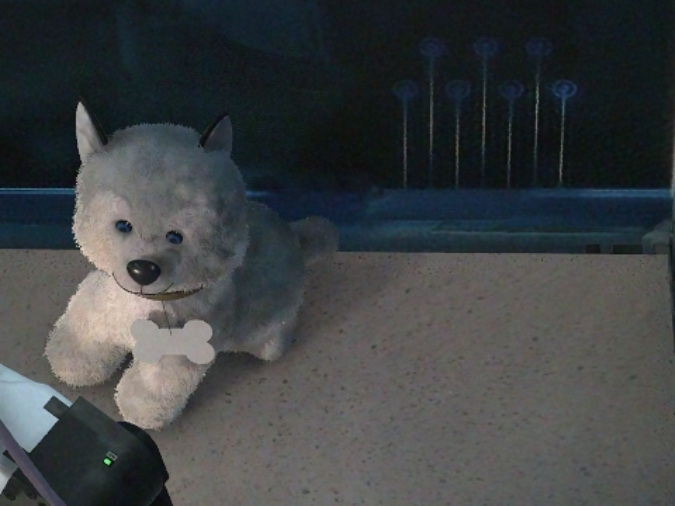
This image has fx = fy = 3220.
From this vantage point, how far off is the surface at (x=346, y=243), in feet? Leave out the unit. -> 8
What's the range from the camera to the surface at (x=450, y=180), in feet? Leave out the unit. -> 8
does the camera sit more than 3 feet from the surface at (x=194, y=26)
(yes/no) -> Yes.
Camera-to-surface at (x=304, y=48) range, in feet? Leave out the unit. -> 7
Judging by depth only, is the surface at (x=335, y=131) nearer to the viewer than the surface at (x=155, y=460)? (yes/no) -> No.
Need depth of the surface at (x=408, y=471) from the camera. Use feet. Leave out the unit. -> 7
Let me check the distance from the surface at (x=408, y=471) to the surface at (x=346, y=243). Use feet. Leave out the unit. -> 1
